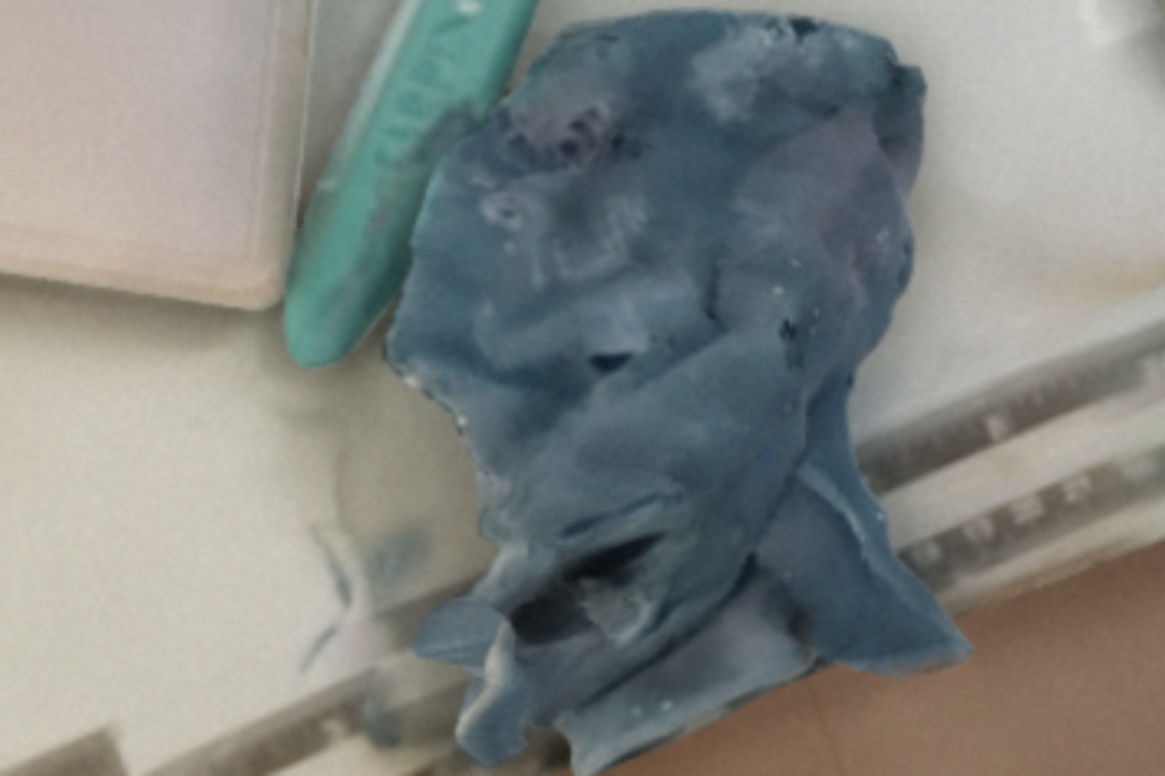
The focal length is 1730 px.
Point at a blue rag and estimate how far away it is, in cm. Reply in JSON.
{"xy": [628, 473], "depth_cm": 25.5}
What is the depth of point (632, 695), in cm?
27.7
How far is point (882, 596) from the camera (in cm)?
28.2
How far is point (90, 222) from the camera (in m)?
0.280
